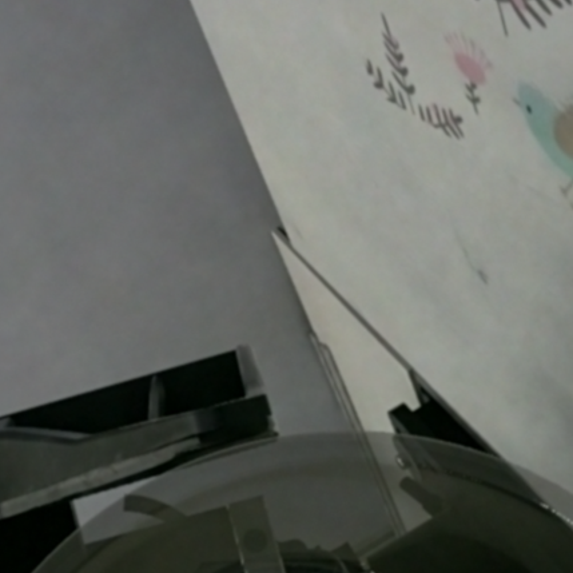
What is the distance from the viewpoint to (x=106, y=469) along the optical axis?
20.4 cm

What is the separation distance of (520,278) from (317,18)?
13.8 centimetres

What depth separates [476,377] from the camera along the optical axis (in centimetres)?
53.6

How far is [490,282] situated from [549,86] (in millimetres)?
138

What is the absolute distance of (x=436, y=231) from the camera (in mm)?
480

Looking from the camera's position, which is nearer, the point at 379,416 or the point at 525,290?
the point at 525,290

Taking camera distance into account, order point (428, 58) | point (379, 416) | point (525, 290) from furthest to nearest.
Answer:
point (379, 416) > point (525, 290) > point (428, 58)

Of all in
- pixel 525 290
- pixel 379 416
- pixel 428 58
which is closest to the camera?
pixel 428 58

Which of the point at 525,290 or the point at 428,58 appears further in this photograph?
the point at 525,290

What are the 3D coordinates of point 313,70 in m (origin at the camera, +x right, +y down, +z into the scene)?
(0.011, -0.093, 0.519)

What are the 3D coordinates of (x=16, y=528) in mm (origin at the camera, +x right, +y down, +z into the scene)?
(-62, 56, 259)

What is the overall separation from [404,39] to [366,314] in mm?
287

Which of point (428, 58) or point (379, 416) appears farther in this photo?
point (379, 416)

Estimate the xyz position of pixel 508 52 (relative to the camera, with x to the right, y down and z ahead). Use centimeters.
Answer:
(6.2, -6.4, 33.7)

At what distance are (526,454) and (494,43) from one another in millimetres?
240

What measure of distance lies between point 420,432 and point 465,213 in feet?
0.72

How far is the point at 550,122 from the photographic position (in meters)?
0.33

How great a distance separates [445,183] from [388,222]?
9.6 centimetres

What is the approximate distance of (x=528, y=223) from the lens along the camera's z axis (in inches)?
15.33

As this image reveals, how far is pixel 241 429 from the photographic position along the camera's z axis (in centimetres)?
18.4

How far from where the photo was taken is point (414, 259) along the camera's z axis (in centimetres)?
52.8

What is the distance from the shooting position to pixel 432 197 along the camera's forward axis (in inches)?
18.20

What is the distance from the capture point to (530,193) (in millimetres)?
375
